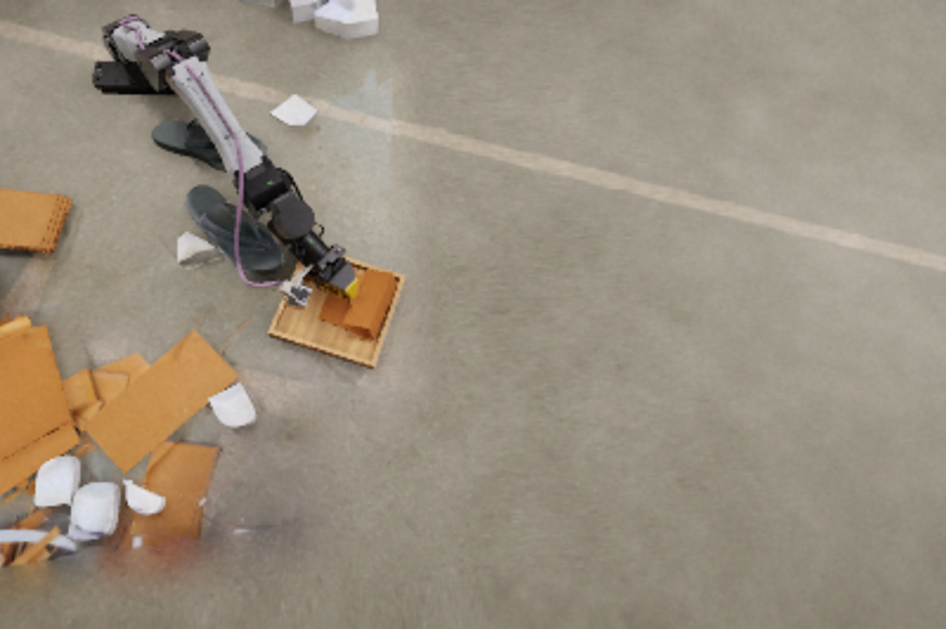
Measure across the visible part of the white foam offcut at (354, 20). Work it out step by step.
Real size ≈ 15.0 cm
Opposite edges: (315, 20), (377, 20)
Size in the image = 377 − 315 = 62 px
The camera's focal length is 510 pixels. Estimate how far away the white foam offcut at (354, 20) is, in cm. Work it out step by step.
Distance from the camera = focal length × real size / size in the image = 510 × 15.0 / 62 = 123.4 cm
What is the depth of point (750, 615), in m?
0.908
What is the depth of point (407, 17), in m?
1.292
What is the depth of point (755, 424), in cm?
103.0
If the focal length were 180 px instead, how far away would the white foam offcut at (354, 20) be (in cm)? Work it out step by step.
Distance from the camera = focal length × real size / size in the image = 180 × 15.0 / 62 = 43.5 cm
